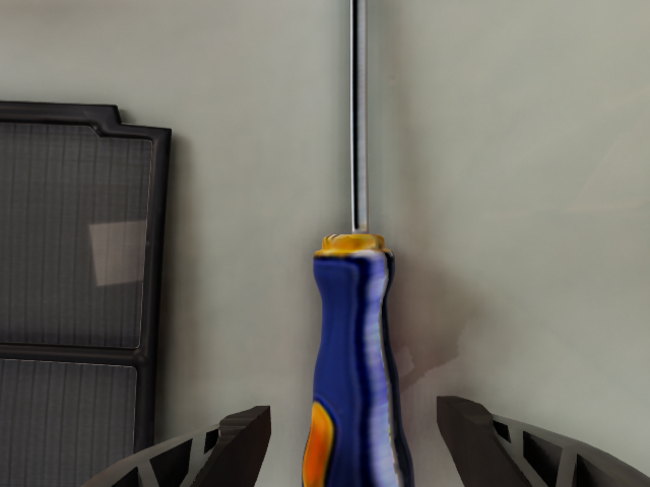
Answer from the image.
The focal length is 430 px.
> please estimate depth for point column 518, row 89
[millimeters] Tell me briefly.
The depth at point column 518, row 89 is 123 millimetres.
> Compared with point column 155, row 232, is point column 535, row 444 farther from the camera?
no
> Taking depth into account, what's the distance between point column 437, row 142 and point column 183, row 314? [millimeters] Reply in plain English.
Straight-line distance, point column 437, row 142 to point column 183, row 314: 93 millimetres.
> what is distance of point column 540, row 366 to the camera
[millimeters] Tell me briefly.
The depth of point column 540, row 366 is 129 millimetres.
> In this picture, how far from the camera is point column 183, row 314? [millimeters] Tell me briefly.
Point column 183, row 314 sits 134 millimetres from the camera.
